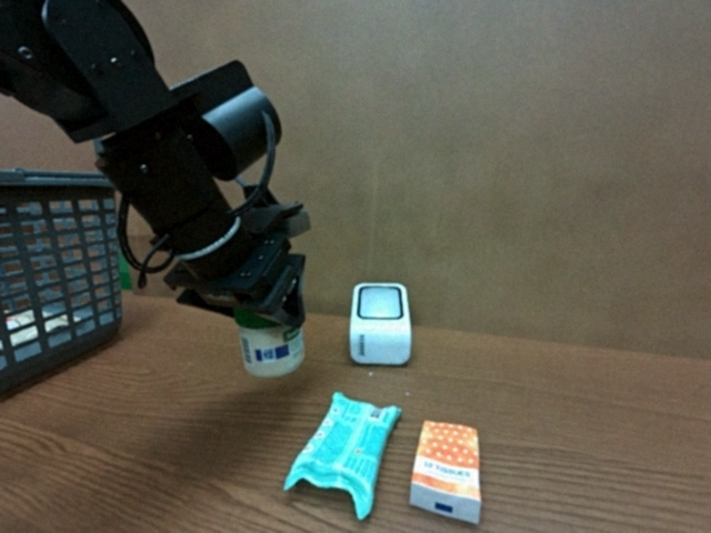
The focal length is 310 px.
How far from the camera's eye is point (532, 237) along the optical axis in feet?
1.582

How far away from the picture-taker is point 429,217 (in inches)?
20.67

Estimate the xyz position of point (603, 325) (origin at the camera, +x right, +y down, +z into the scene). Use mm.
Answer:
(387, 93, 477)

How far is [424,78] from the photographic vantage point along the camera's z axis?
0.485 meters

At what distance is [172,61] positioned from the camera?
61.2 cm

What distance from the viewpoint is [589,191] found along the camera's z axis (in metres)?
0.448

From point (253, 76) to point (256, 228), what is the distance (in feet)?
1.471

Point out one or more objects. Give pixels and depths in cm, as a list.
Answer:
- grey plastic basket (59,348): 43.3 cm
- jar (271,355): 30.6 cm
- white barcode scanner (382,313): 46.1 cm

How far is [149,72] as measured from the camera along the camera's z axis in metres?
0.167

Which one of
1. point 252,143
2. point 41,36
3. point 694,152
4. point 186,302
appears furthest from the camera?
point 694,152

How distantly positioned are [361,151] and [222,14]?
368 mm

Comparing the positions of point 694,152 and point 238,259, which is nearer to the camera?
point 238,259

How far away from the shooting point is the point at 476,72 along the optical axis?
462 mm

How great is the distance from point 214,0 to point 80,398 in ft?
2.251

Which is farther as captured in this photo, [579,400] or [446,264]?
[446,264]

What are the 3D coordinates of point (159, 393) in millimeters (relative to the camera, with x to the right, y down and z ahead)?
(-252, 163, 393)

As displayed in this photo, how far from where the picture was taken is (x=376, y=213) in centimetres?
55.3

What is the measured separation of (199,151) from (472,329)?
48.9cm
